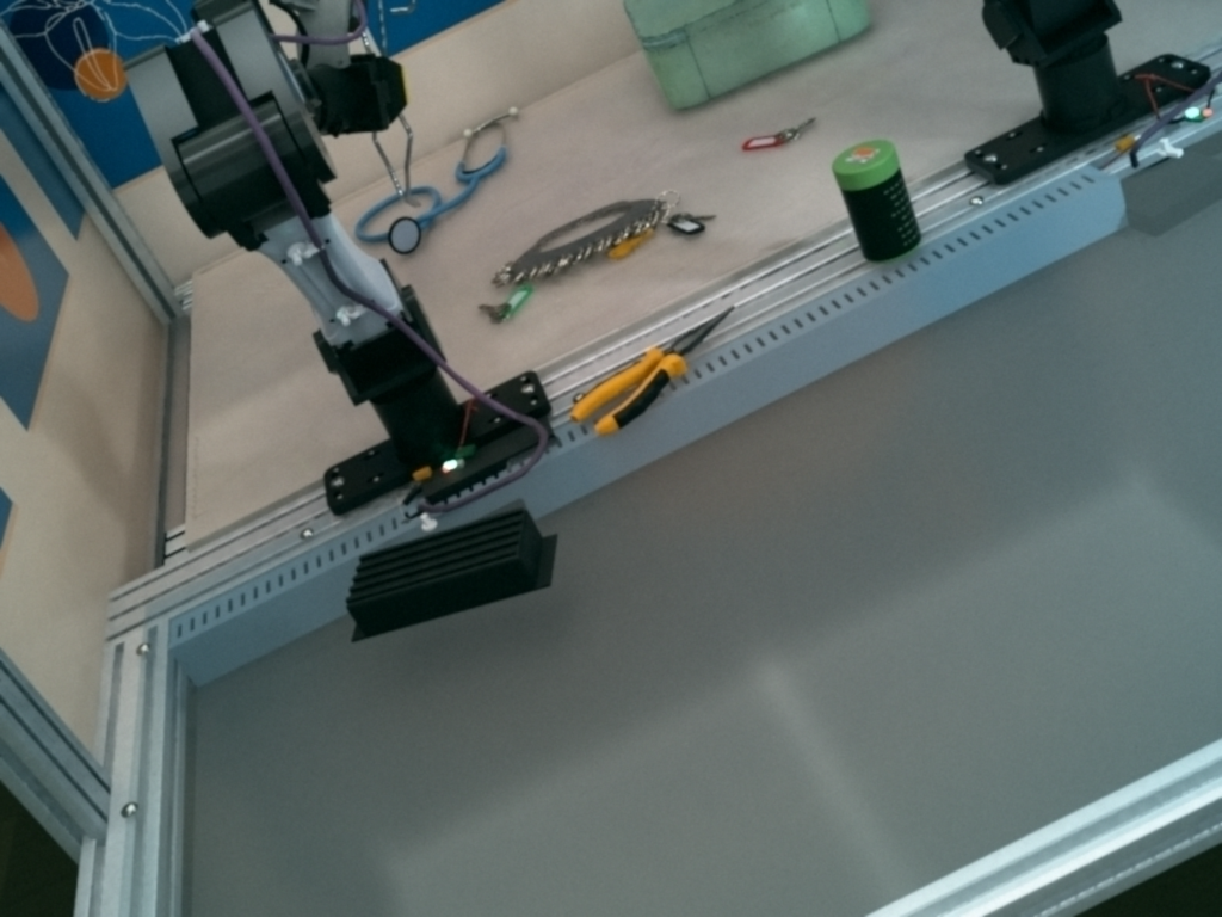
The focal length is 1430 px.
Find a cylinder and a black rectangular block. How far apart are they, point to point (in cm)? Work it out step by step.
Cylinder: at (864, 194), depth ≈ 111.3 cm
Black rectangular block: at (440, 560), depth ≈ 99.2 cm
Difference across the image ≈ 41.9 cm
Depth difference = 111.3 − 99.2 = 12.1 cm
Total distance = √(difference across the image² + depth difference²) = √(41.9² + 12.1²) = 43.6 cm
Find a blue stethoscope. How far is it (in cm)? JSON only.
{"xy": [408, 234], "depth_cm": 158.7}
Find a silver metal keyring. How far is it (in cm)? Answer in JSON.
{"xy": [582, 244], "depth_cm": 140.4}
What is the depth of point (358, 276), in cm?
103.3
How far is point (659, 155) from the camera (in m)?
1.54
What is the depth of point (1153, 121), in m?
1.18
